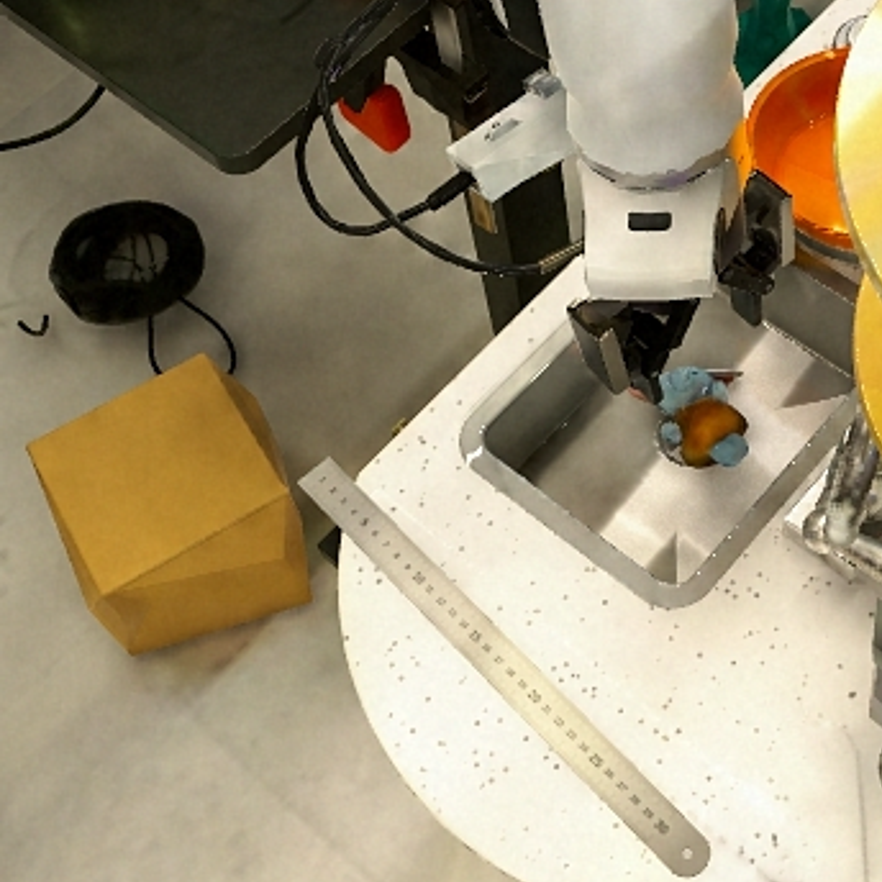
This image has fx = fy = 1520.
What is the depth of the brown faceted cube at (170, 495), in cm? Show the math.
Physical span ~ 24.5 cm
Edges: (130, 389), (222, 630)
Apparent span = sqrt((222 - 130)**2 + (630 - 389)**2) = 258 px
Distance = focal length * physical span / apparent span = 1520 * 24.5 / 258 = 144.3 cm
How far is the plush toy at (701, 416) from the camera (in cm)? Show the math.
Physical span ~ 6.3 cm
Edges: (698, 369), (706, 466)
Apparent span = sqrt((706 - 698)**2 + (466 - 369)**2) = 97 px
Distance = focal length * physical span / apparent span = 1520 * 6.3 / 97 = 98.7 cm
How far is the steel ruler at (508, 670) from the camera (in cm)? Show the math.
Physical span ~ 32.9 cm
Edges: (311, 469), (702, 869)
Apparent span = sqrt((702 - 311)**2 + (869 - 469)**2) = 559 px
Distance = focal length * physical span / apparent span = 1520 * 32.9 / 559 = 89.5 cm
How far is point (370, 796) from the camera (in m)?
1.39
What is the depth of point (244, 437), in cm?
137.7
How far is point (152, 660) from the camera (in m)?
1.46
